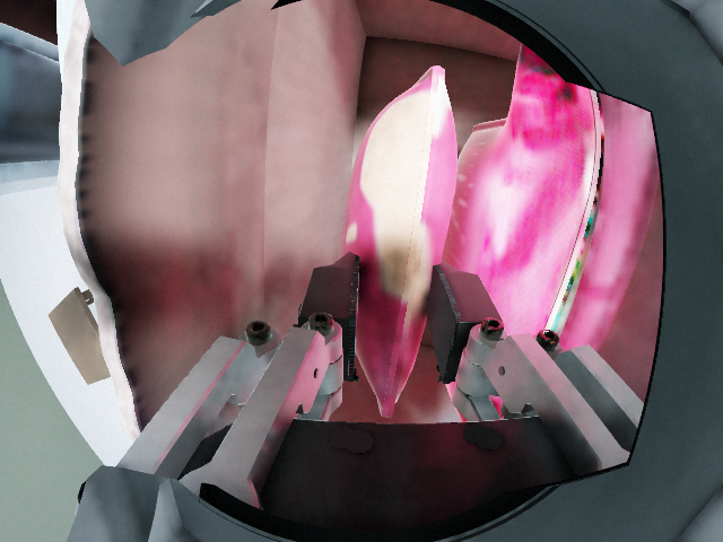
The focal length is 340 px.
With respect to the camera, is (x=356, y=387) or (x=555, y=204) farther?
(x=356, y=387)

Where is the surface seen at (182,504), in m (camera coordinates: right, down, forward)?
(-0.009, 0.011, 0.012)

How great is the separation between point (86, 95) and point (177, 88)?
16mm

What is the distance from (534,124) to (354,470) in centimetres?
10.4

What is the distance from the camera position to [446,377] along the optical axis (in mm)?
85

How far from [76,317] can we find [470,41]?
3.391 ft

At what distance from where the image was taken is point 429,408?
0.587 ft

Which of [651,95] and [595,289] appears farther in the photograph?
[595,289]

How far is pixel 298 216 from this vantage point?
0.120 metres

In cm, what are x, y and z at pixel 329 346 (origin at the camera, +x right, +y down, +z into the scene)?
(-0.7, 1.5, 6.8)

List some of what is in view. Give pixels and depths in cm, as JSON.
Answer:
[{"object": "pink packet", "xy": [382, 186], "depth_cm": 10.7}]

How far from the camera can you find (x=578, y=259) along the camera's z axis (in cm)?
8.8

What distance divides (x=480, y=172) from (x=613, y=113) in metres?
0.059

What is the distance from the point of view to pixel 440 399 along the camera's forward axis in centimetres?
18.8

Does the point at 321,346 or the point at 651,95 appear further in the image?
the point at 321,346

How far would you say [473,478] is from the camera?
0.039 m

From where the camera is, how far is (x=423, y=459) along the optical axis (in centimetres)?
4.3

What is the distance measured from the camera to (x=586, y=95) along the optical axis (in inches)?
2.88
